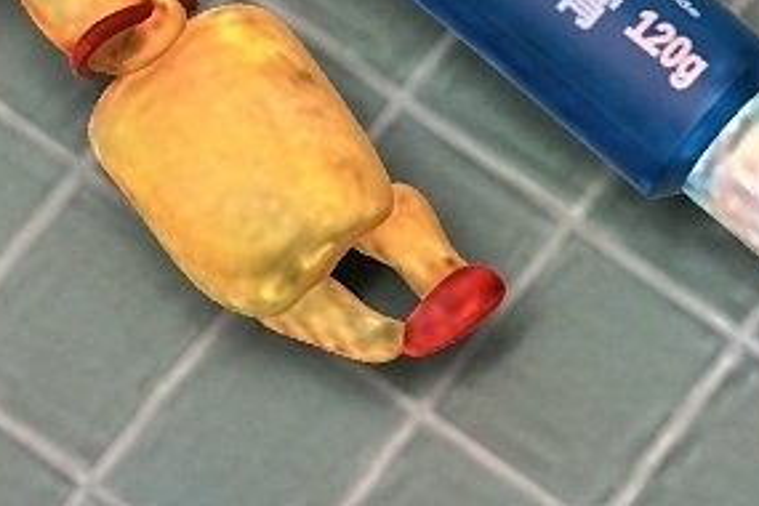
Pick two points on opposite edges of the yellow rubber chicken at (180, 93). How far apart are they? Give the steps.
True size ≈ 4.2 cm
Opposite edges: (100, 162), (271, 16)
Size in the image = √((271 − 100)² + (162 − 16)²) = 225 px
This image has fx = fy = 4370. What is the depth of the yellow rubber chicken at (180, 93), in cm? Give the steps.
Depth = focal length × true size / size in the image = 4370 × 4.2 / 225 = 81.6 cm
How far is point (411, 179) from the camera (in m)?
0.833
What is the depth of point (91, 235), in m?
0.822
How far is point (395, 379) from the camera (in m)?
0.819
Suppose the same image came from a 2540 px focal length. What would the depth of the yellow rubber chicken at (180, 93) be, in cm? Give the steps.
Depth = focal length × true size / size in the image = 2540 × 4.2 / 225 = 47.4 cm
